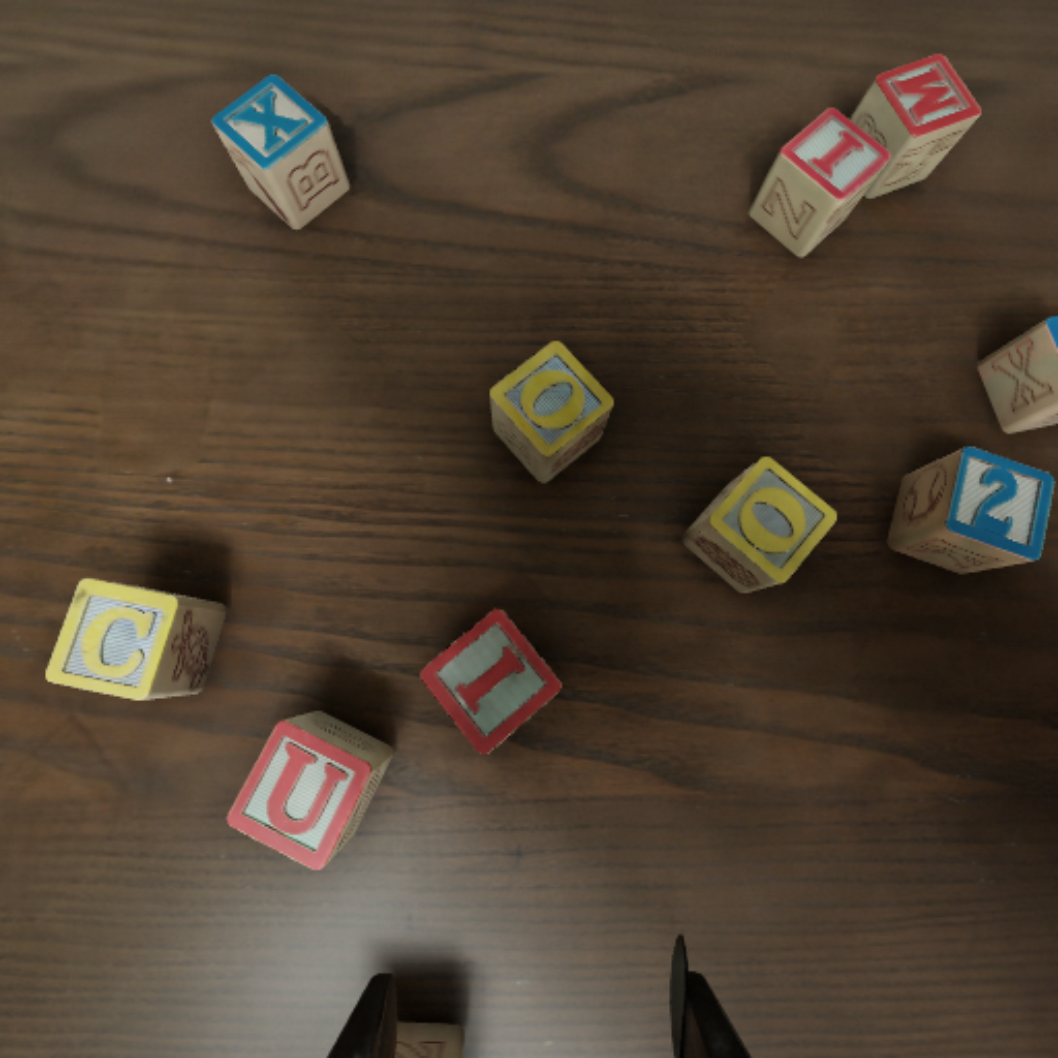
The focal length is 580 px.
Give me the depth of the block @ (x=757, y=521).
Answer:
177 millimeters
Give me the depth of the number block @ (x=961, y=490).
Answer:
181 millimeters
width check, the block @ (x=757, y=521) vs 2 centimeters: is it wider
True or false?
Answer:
true
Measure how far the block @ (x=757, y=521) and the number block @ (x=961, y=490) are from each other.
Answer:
66 millimeters
